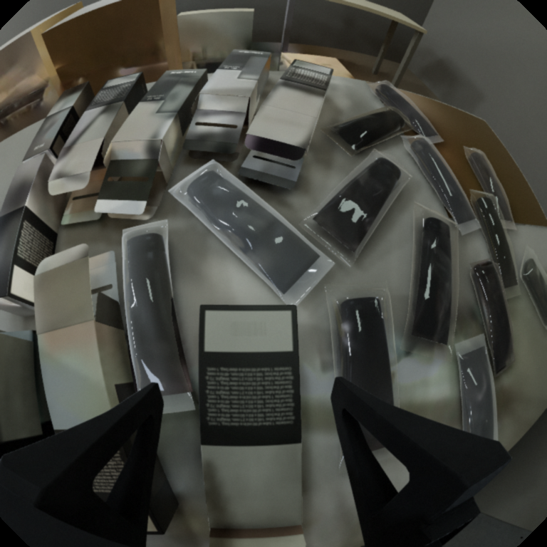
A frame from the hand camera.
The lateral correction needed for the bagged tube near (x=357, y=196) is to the right.
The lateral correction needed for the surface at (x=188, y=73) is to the left.
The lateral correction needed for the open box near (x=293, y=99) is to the right.
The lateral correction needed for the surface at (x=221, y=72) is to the left.
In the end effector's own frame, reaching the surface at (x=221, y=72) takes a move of 33 mm to the left, 256 mm up and 254 mm forward.
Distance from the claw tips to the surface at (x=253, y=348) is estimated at 50 mm.
